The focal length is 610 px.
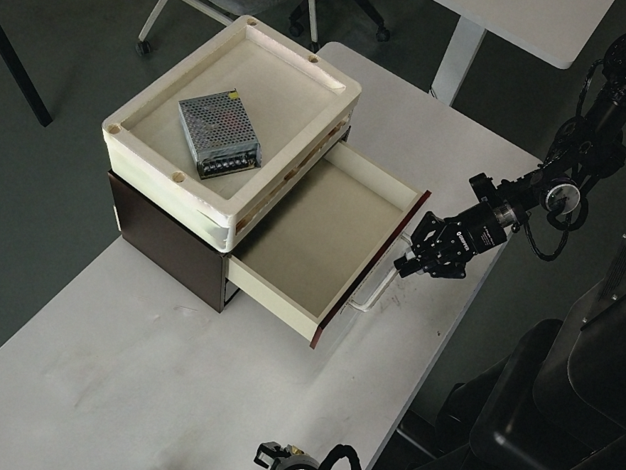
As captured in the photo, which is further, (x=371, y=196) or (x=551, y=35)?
(x=551, y=35)

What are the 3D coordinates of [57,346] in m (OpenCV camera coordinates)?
(-0.432, 0.188, 1.027)

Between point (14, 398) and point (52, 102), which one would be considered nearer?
point (14, 398)

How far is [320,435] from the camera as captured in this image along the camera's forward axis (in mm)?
1021

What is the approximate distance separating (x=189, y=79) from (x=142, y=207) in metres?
0.22

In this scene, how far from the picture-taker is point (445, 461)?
116.3cm

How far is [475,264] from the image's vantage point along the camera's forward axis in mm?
1237

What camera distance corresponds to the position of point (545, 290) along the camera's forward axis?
2.12m

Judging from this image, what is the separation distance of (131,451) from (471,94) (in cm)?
206.0

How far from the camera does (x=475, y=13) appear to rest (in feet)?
5.38

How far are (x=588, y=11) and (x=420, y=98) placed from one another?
0.66 meters

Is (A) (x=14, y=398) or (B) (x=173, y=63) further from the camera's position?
(B) (x=173, y=63)

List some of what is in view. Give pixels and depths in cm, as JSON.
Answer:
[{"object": "silver metal power supply", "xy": [236, 146], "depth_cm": 88.2}, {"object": "cabinet", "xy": [358, 198], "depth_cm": 112.0}, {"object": "cream box", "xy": [268, 84], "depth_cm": 101.1}]

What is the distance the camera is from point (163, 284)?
3.652 feet

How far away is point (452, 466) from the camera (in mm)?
1106

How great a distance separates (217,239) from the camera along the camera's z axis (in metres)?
0.90

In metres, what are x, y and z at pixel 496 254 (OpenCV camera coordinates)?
(0.372, 0.039, 1.257)

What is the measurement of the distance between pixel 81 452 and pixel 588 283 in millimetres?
1794
